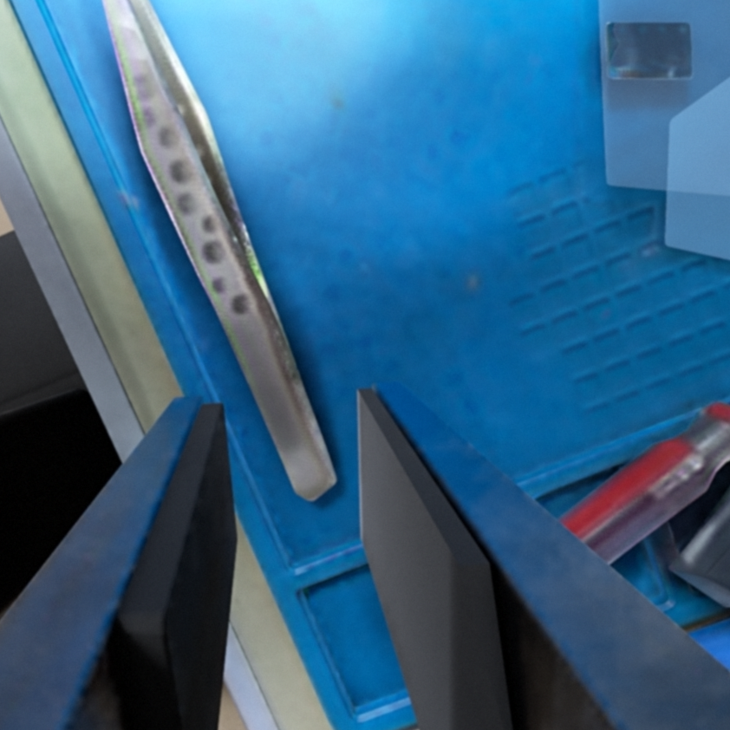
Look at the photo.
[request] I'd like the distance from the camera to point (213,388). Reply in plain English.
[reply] I'd say 4.5 inches.
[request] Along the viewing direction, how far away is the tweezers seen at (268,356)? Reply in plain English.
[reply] Its depth is about 4.1 inches.
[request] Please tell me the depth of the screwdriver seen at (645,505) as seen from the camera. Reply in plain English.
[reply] Its depth is about 4.4 inches.
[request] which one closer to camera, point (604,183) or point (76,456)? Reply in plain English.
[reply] That would be point (604,183).
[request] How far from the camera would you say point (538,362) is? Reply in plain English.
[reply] I'd estimate 4.9 inches.
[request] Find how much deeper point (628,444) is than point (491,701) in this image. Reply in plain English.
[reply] The gap is 3.7 inches.
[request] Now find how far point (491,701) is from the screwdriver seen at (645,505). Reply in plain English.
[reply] That's roughly 3.7 inches.
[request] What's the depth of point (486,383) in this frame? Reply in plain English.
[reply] The camera is 4.8 inches from point (486,383).
